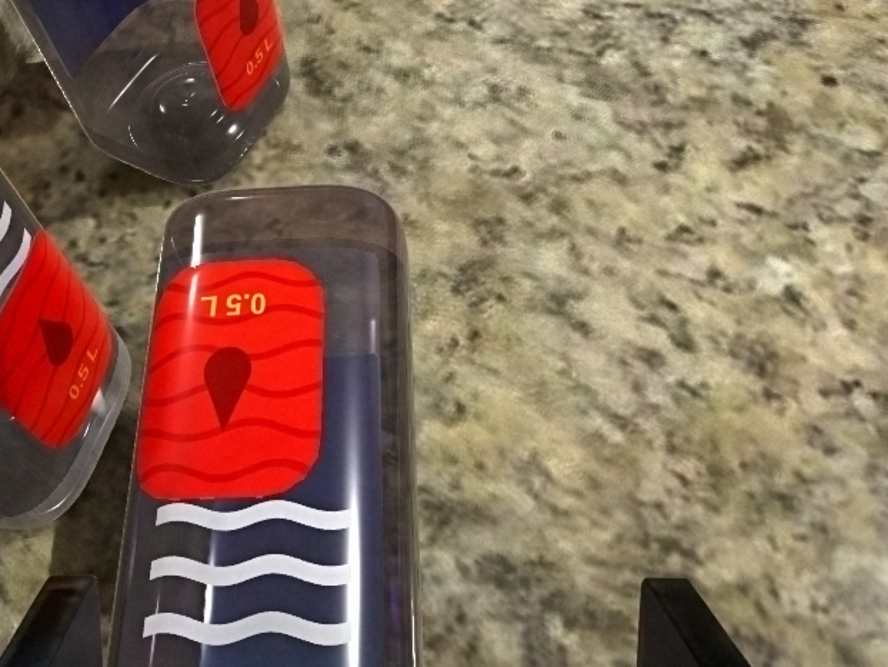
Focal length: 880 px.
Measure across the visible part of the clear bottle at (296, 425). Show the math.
Actual span ≈ 5.9 cm
Edge pixels: (137, 425), (415, 425)
Span in the image = 415 − 137 = 278 px
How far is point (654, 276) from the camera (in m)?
0.25
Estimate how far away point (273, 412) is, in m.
0.18
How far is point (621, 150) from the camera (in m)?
0.28
